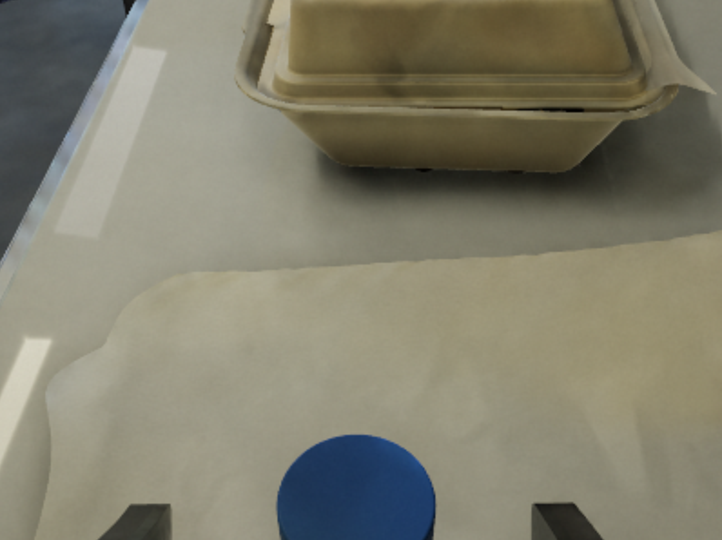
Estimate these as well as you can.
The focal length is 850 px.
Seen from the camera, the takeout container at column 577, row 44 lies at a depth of 0.28 m.
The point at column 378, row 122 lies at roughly 0.30 m from the camera.
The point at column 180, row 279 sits 0.28 m from the camera.
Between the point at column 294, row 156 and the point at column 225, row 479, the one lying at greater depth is the point at column 294, row 156.
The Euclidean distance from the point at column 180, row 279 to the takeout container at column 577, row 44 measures 0.15 m.
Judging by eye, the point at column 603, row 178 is 0.32 m from the camera.
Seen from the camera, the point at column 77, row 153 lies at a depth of 0.34 m.
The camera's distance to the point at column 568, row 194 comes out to 0.31 m.
